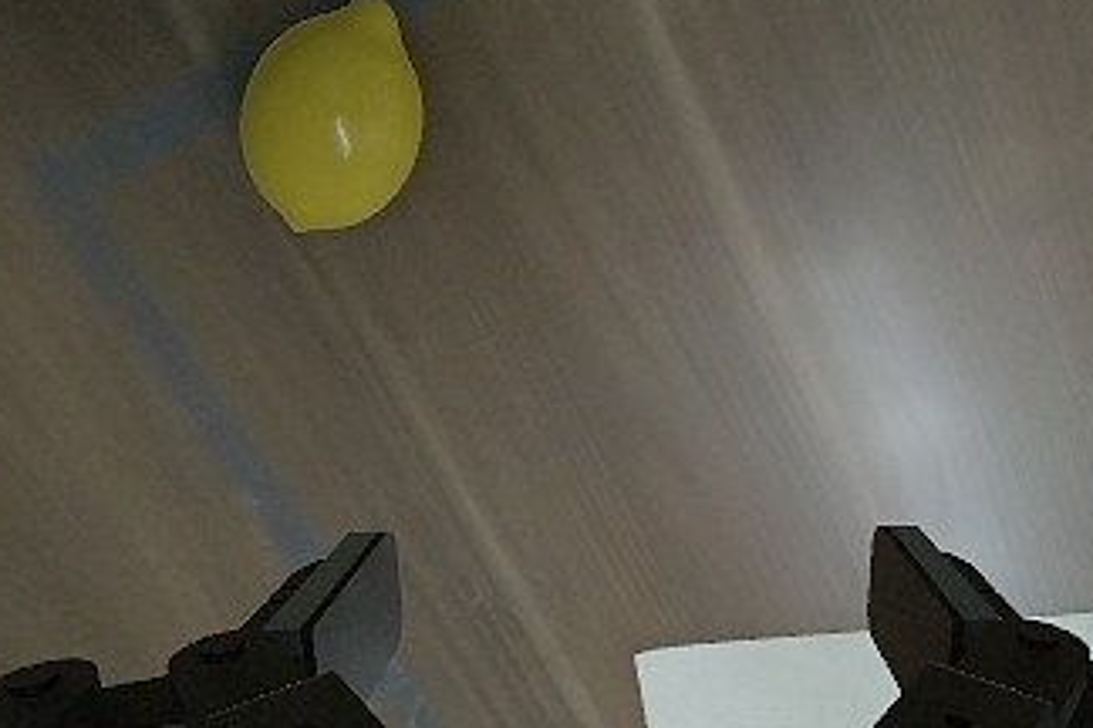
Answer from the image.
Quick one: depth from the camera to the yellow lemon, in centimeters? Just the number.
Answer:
28.1
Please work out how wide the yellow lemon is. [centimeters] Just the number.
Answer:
6.6
